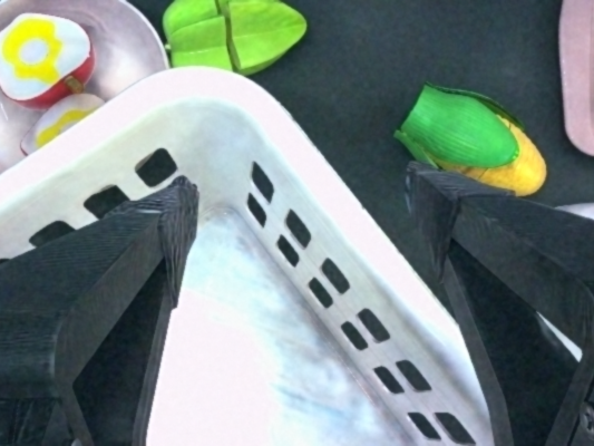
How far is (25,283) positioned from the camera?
0.09 metres

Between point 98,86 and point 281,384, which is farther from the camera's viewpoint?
point 98,86

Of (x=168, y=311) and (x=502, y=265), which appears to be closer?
(x=502, y=265)

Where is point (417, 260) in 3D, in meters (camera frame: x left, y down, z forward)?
(-0.065, 0.020, 0.325)

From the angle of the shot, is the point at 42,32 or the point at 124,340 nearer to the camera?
the point at 124,340

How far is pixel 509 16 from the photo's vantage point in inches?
14.14

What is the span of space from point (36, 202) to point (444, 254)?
154mm

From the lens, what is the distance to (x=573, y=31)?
1.126ft

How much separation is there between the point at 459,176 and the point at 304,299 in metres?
0.18

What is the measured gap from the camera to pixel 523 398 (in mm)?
110

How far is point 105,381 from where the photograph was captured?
11.3 centimetres

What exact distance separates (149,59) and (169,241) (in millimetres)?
240

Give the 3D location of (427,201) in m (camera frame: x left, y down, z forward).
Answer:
(-0.029, -0.005, 0.134)

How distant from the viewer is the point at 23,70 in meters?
0.32

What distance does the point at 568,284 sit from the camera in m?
0.08

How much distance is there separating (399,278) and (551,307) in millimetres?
118

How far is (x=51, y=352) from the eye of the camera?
0.244ft
